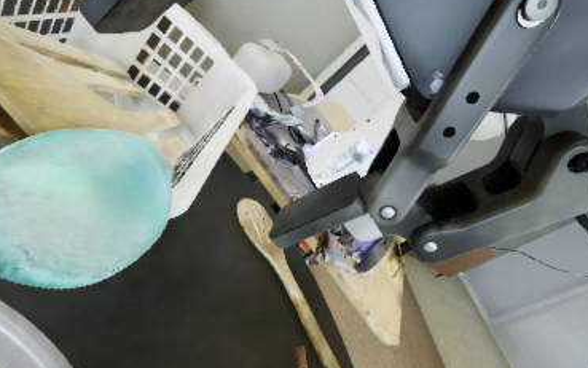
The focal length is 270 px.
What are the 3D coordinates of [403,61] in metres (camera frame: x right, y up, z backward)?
(0.027, 0.030, -0.064)

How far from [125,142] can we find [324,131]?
1.894 feet

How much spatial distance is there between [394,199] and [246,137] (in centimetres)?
49.9

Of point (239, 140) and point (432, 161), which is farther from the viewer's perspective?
point (239, 140)

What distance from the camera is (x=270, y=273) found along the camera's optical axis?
0.360m

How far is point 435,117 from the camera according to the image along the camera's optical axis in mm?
63

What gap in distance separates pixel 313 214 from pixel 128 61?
0.379m

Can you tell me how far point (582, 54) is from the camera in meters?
0.055

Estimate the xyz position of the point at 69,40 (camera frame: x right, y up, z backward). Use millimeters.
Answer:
(-239, 155, -317)

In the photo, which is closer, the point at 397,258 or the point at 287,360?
the point at 287,360

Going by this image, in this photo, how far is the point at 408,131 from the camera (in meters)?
0.074

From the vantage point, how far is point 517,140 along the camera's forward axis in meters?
0.081

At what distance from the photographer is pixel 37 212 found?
0.092 metres

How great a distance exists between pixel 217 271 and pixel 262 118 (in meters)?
0.373

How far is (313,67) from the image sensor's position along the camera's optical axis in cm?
175.0

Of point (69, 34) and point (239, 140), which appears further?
point (239, 140)

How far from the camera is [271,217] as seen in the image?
431mm
